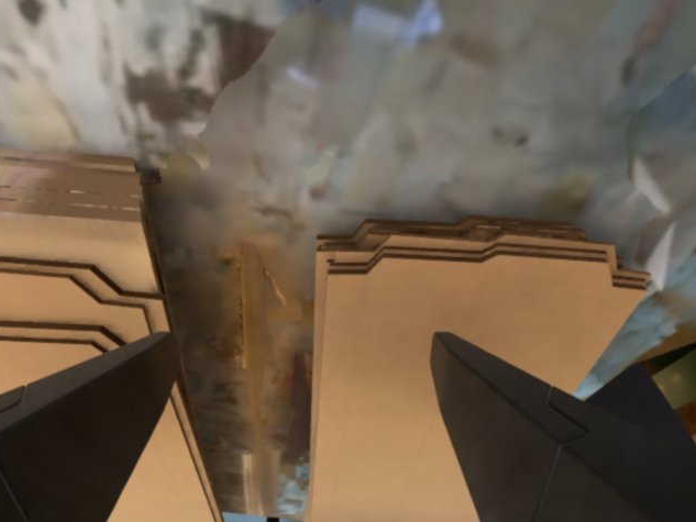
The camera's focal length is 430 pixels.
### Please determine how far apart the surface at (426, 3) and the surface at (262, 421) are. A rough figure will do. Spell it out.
twenty-three centimetres

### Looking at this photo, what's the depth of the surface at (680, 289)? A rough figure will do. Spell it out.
twenty centimetres

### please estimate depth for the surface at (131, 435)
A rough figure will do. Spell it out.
nine centimetres

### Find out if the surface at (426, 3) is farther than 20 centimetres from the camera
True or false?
false

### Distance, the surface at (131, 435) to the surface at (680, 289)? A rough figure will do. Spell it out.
twenty-three centimetres

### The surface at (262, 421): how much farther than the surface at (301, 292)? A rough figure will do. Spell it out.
seven centimetres

